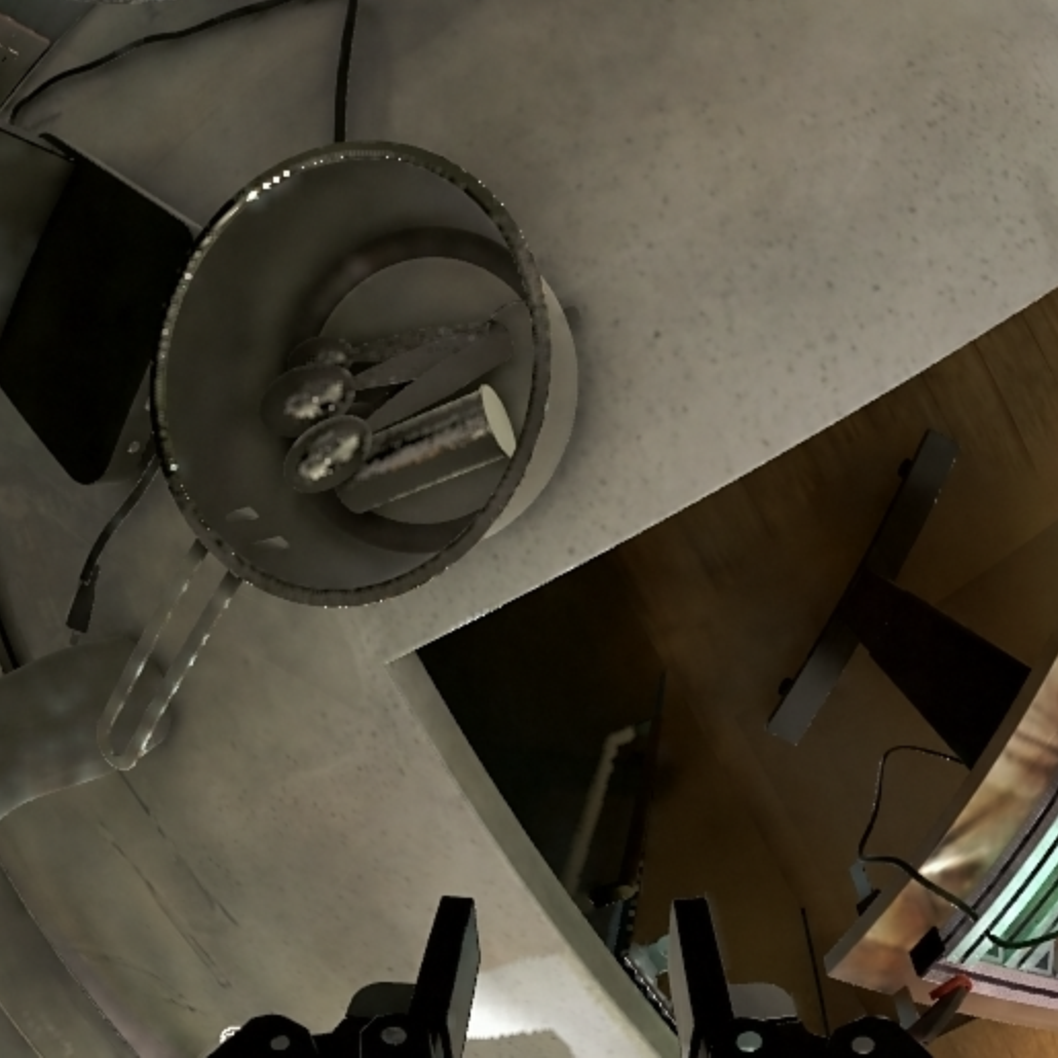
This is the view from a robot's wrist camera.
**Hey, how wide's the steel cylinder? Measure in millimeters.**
~30 millimetres.

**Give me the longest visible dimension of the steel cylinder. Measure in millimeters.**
~87 millimetres.

